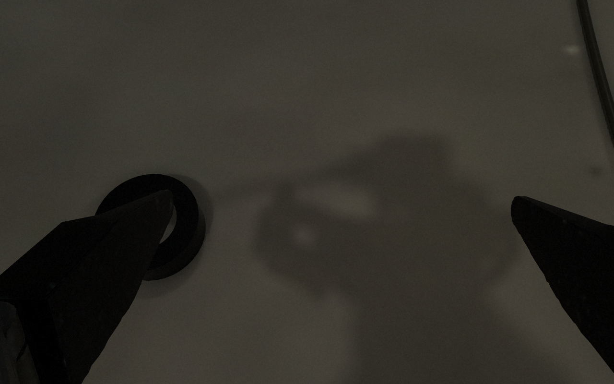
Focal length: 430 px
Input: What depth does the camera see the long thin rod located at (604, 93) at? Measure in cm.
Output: 28.9 cm.
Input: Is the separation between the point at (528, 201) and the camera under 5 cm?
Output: No.
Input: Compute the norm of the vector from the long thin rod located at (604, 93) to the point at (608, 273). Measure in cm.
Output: 26.3 cm.
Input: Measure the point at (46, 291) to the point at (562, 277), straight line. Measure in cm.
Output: 10.4 cm.
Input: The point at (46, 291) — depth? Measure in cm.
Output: 7.0 cm.
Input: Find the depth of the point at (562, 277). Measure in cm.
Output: 9.8 cm.
